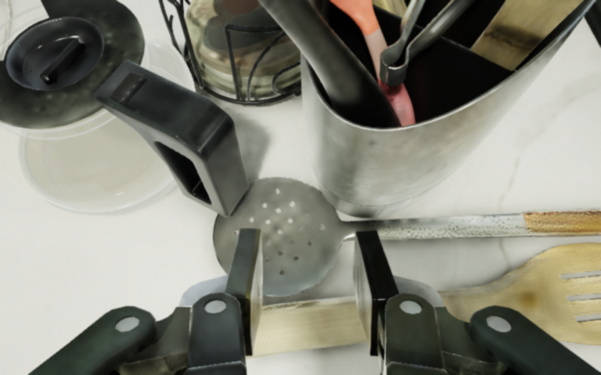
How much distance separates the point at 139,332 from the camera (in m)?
0.09

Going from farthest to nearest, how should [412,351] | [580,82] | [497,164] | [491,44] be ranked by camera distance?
[580,82] > [497,164] > [491,44] > [412,351]

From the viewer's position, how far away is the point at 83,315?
0.26m

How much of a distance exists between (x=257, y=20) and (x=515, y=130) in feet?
0.70

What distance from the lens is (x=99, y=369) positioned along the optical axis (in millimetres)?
85

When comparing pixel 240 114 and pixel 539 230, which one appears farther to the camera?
pixel 240 114

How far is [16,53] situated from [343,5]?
6.90 inches

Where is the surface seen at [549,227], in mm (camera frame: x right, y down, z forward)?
(164, 27, 279)

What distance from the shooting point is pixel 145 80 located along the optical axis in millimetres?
211

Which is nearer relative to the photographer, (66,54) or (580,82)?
(66,54)

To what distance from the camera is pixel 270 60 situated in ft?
0.98

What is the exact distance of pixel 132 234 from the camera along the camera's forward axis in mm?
285

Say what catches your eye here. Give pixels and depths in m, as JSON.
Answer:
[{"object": "black wire holder", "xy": [260, 30], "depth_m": 0.253}, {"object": "slotted spoon", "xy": [569, 220], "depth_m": 0.281}]

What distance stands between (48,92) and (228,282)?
0.16 m

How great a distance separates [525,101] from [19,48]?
0.35 meters

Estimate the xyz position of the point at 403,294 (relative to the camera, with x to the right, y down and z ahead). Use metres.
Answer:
(0.026, 0.027, 0.105)

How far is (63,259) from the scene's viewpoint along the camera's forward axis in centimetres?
27.7

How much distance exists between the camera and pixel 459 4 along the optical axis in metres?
0.20
